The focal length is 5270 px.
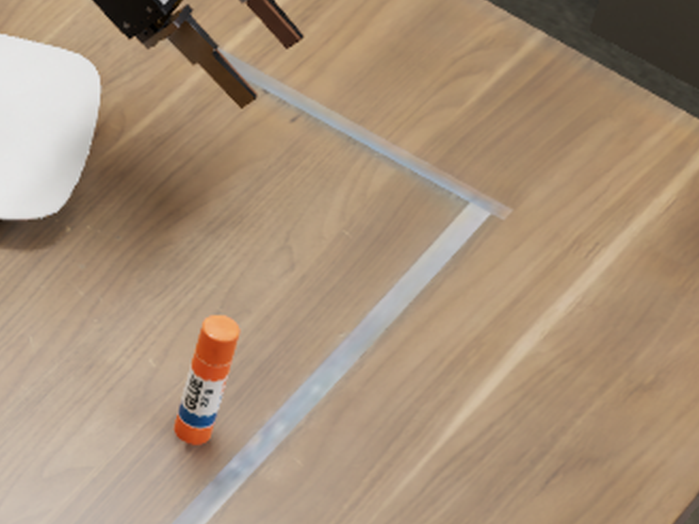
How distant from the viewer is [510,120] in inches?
161.20

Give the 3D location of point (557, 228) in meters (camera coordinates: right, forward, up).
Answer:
(0.158, 4.012, 0.025)

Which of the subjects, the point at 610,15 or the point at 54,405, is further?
the point at 610,15

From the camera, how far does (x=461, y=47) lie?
414.6cm

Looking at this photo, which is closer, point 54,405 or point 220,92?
point 54,405

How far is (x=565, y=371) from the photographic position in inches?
153.40

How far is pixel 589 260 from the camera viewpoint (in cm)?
399.3

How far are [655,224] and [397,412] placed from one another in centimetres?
32.5

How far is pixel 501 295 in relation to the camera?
3943mm

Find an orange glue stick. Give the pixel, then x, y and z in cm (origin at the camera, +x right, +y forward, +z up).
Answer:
(199, 403), at (-10.6, 372.6, -10.0)

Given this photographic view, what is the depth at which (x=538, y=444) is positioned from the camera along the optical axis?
3833 mm

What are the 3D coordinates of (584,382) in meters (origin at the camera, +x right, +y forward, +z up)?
(0.174, 3.892, -0.089)

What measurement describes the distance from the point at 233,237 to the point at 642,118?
15.32 inches

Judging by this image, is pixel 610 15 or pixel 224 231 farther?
pixel 610 15

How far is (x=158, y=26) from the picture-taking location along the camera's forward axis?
380.2 cm

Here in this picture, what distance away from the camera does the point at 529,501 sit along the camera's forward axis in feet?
12.423

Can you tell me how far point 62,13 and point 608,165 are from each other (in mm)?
438

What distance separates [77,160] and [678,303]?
0.466 metres
